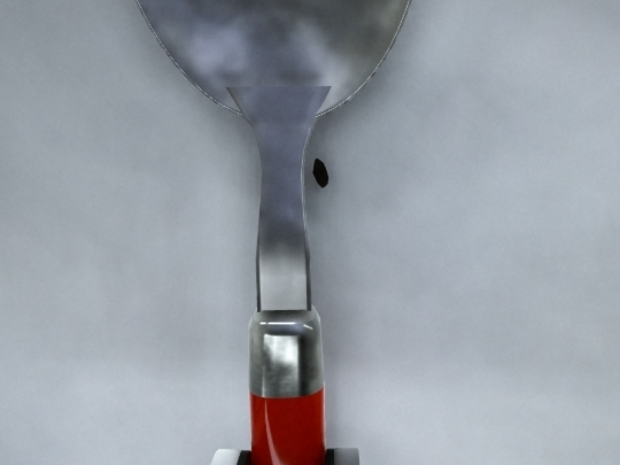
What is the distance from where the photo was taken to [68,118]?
0.09 m

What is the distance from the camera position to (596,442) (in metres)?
0.11

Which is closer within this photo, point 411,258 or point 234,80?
point 234,80

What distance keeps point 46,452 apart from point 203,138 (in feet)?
0.36

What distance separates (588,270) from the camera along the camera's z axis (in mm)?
96

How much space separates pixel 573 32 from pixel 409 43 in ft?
0.12

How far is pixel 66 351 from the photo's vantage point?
0.11 m

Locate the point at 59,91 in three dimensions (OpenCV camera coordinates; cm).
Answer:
(-5.8, -3.3, 8.8)

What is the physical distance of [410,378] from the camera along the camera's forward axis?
0.11 metres

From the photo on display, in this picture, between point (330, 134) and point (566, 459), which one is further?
point (566, 459)

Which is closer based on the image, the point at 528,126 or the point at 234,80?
the point at 234,80

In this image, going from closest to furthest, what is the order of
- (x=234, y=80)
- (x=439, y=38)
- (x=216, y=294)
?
(x=234, y=80), (x=439, y=38), (x=216, y=294)

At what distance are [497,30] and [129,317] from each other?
0.12 m

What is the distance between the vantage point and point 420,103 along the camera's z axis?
0.09 metres

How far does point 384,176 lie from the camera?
0.299 ft

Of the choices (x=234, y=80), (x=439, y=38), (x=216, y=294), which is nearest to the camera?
(x=234, y=80)

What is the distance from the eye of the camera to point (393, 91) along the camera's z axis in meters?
0.09

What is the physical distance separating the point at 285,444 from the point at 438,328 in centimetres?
5.5

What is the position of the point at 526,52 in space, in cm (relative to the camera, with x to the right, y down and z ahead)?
(5.0, -4.1, 8.2)

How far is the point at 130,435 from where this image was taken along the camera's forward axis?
0.12m

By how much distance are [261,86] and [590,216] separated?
0.09m

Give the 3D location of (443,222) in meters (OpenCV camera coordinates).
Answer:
(0.035, -0.003, 0.094)

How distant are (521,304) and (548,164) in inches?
1.51
